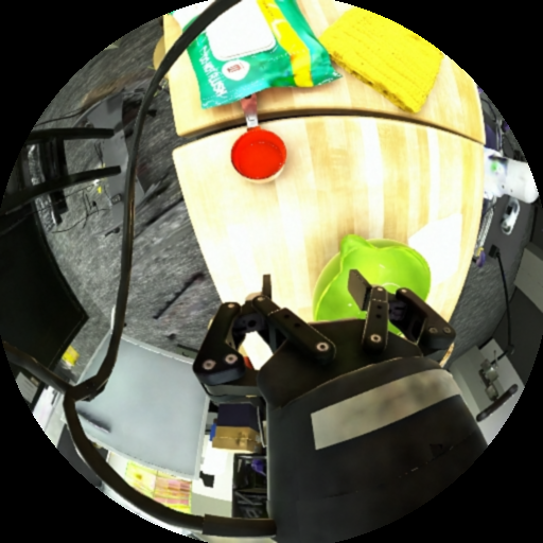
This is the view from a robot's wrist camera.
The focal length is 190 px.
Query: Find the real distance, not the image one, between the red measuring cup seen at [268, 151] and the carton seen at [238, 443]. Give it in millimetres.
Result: 1754 mm.
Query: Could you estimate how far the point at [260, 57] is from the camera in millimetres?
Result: 114 mm.
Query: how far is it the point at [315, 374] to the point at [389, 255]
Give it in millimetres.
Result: 267 mm.
